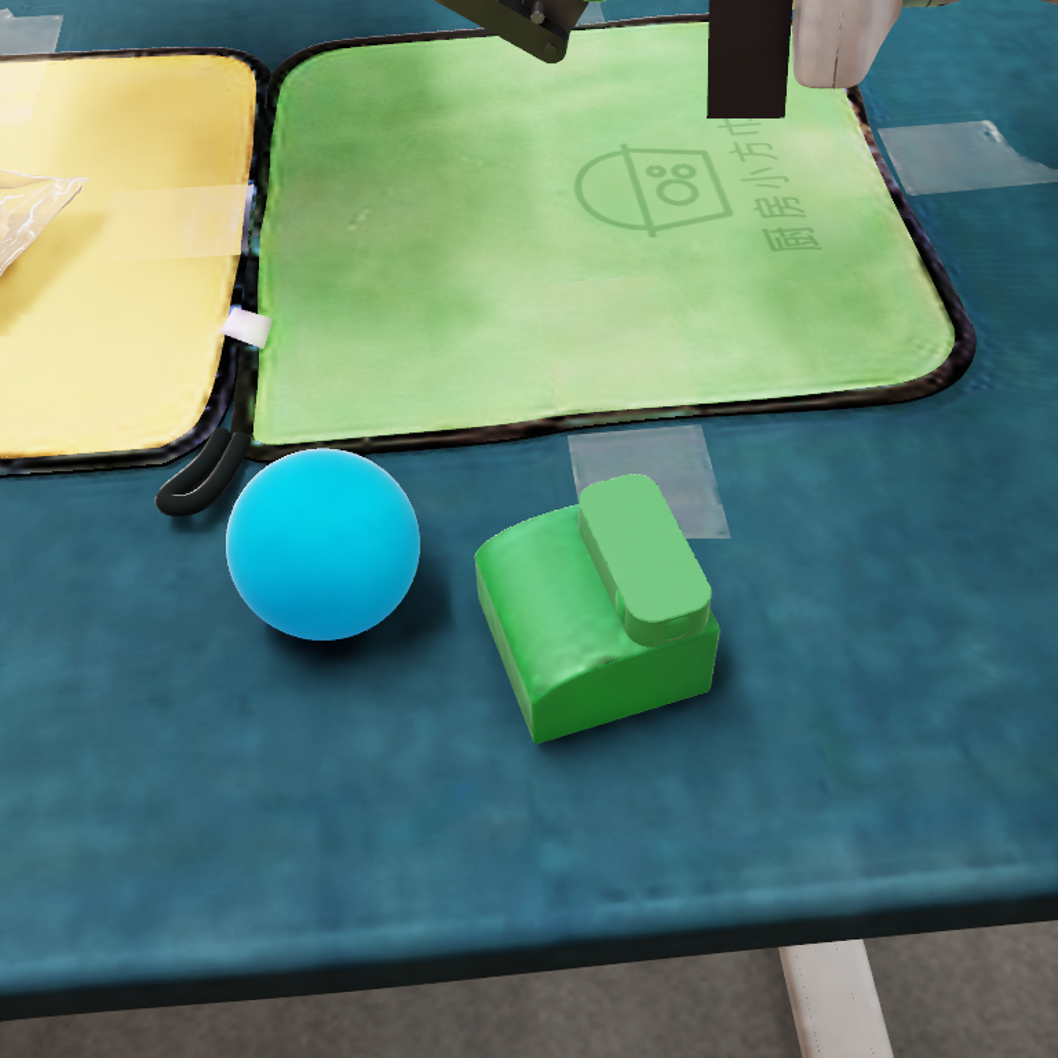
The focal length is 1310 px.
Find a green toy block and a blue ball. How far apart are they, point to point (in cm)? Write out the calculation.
Green toy block: at (641, 606), depth: about 39.5 cm
Blue ball: at (316, 554), depth: about 40.6 cm
Gap across the image: about 10.1 cm
Depth gap = 40.6 - 39.5 = 1.1 cm
Total distance = sqrt(gap across the image^2 + depth gap^2) = sqrt(10.1^2 + 1.1^2) = 10.2 cm
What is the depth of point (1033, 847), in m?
0.399
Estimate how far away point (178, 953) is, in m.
0.383
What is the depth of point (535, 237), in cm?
58.3
